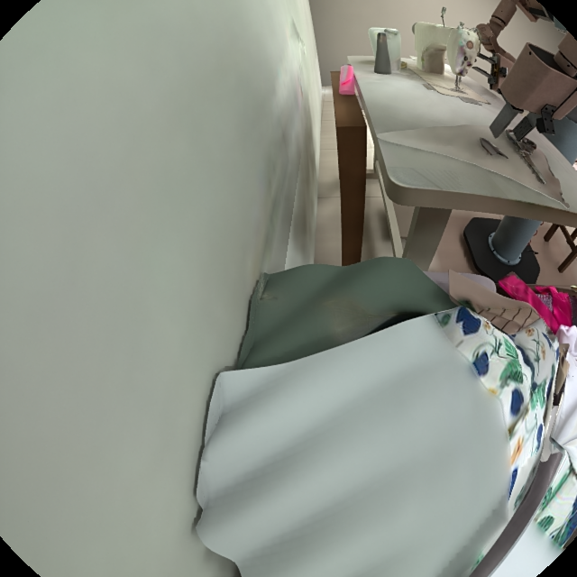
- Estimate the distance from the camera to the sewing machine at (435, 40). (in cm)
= 50
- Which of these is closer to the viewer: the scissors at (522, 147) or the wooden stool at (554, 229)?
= scissors
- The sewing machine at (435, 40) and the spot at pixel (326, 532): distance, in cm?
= 122
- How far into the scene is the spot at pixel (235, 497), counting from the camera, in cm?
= 19
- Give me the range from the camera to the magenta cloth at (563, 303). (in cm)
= 47
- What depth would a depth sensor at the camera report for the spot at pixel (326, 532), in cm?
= 16
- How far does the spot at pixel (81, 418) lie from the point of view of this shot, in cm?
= 10
